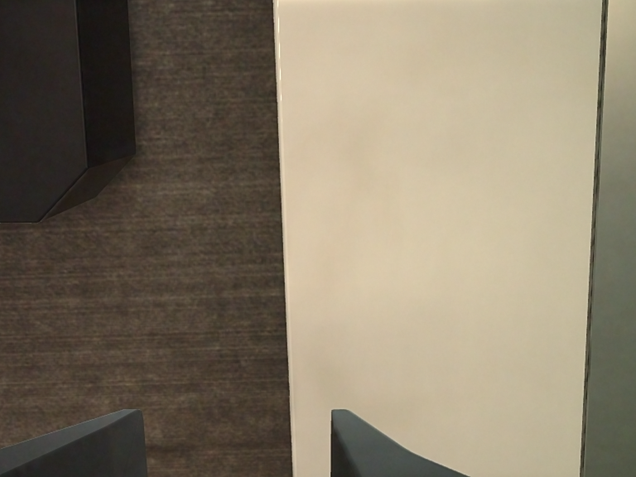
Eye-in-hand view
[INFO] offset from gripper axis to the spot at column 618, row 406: 11.8 centimetres to the right, 6.2 centimetres down
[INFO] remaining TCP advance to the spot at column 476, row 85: 13.4 centimetres
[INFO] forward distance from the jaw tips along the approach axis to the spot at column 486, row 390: 12.7 centimetres
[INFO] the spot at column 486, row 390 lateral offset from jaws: 7.2 centimetres to the right
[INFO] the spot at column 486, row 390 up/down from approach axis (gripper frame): 5.7 centimetres down
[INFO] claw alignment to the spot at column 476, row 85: 6.3 centimetres to the right, 4.8 centimetres up
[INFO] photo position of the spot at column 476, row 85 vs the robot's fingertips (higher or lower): higher
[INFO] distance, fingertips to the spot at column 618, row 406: 18.2 centimetres
